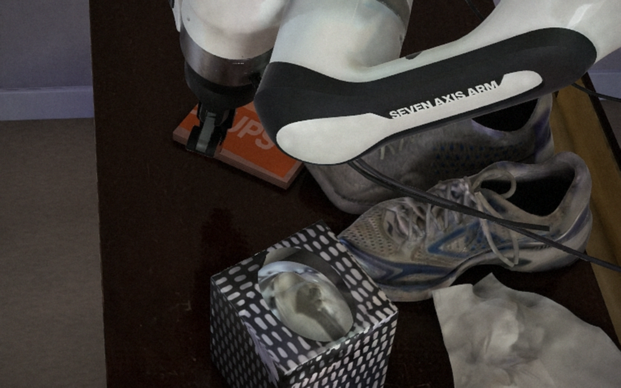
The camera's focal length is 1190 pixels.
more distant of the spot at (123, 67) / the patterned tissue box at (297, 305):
the spot at (123, 67)
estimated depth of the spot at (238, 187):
4.0 feet
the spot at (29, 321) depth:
6.7 feet
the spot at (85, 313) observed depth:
6.7 feet
